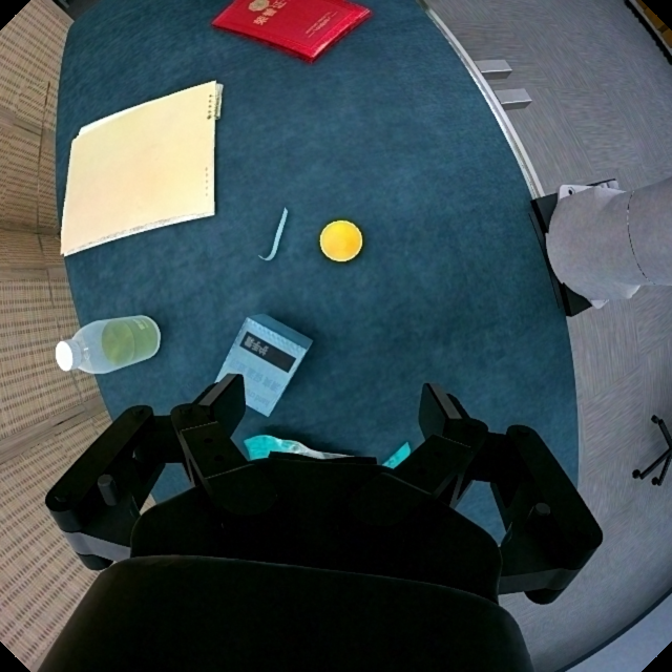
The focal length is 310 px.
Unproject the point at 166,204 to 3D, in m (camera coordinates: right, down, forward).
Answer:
(-0.225, -0.175, 0.347)

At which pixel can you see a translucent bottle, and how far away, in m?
[134,340], 0.318 m

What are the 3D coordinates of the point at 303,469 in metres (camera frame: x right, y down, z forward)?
(-0.008, 0.035, 0.077)

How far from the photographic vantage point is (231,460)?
0.229ft

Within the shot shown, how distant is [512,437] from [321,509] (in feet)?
0.22

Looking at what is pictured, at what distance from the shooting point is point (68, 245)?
359mm

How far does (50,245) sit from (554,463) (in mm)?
1635

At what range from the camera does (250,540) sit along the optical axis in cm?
5.2

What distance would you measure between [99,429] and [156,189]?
972 mm

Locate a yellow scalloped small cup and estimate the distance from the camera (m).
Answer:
(340, 236), 0.359 m

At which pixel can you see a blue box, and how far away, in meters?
[263,372], 0.314 meters

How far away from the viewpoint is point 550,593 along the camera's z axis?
45mm

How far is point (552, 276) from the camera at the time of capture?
0.36 metres

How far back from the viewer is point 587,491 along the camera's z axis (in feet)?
3.94

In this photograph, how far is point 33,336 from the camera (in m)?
0.67

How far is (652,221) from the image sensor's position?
6.67 inches

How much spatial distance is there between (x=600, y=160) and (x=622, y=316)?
792 millimetres

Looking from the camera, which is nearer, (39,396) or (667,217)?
(667,217)

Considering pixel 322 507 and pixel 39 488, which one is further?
pixel 39 488

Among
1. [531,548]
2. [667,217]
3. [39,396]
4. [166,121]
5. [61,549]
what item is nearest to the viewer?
[531,548]
